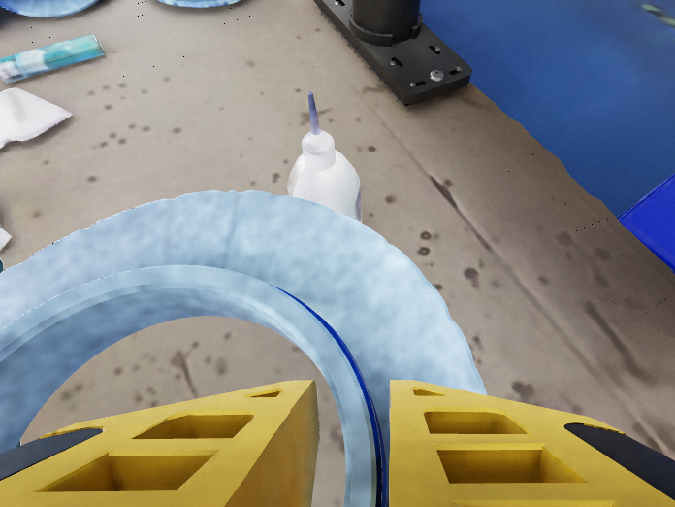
In camera coordinates, the spot at [84, 374] has a depth of 22.5 cm.
How much farther the turquoise lighter at [14, 71] is than the spot at [209, 353] from the camera: 13.8 cm.
The spot at [517, 294] is at a depth of 22.8 cm.
The front-to-back separation from the spot at [422, 90] back to the spot at [476, 72] is 132.6 cm.
From the lens, the spot at [419, 321] is about 8.7 cm away.
Measured from the camera, the spot at [262, 363] is 21.9 cm away.
